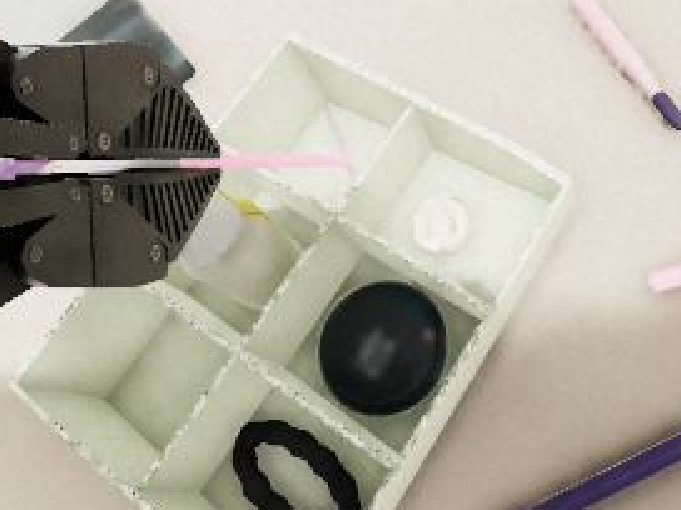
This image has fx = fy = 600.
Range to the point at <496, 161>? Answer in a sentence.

The depth is 11.5 in.

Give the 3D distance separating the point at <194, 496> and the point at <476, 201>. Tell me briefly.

~7.9 in

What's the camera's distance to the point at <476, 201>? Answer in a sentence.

I'd estimate 12.3 in.

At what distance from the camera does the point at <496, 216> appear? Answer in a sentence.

It's 12.1 in away.

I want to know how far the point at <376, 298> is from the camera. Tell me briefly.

Depth: 11.8 in.

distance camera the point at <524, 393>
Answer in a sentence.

The depth is 10.9 in.

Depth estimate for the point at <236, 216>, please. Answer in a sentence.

That's 11.1 in.

